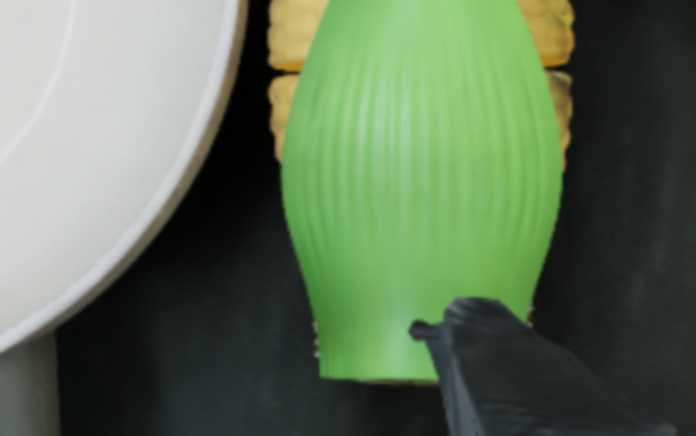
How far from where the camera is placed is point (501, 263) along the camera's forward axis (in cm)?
21.1

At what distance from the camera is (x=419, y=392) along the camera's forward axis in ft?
0.814

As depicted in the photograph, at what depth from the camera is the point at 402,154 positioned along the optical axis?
0.205 metres

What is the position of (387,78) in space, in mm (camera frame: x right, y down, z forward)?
(5, -16, 204)

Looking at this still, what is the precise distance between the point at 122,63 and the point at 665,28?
7.7 cm

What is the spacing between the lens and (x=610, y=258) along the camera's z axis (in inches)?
9.76

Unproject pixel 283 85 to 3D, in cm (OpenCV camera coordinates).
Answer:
(-0.8, -1.7, 22.1)

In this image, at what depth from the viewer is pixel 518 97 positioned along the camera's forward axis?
0.681 ft

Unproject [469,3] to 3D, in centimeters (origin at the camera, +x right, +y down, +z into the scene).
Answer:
(1.4, -2.5, 20.6)

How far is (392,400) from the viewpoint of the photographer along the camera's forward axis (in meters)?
0.248

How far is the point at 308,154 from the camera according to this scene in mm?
211

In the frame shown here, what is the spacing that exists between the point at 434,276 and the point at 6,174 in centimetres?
7.2

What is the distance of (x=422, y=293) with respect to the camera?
209 millimetres

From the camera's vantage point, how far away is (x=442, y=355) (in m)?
0.159
